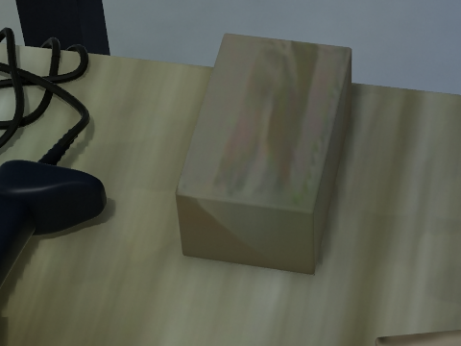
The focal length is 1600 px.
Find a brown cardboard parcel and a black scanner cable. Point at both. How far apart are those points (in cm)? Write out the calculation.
Brown cardboard parcel: pixel (286, 89), depth ≈ 94.9 cm
Black scanner cable: pixel (17, 121), depth ≈ 101.7 cm
Difference in the image plane ≈ 16.6 cm
Depth difference = 101.7 - 94.9 = 6.8 cm
Total distance = √(difference in the image plane² + depth difference²) = √(16.6² + 6.8²) = 17.9 cm
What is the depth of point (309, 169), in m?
0.908
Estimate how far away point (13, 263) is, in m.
0.937
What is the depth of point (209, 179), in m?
0.910
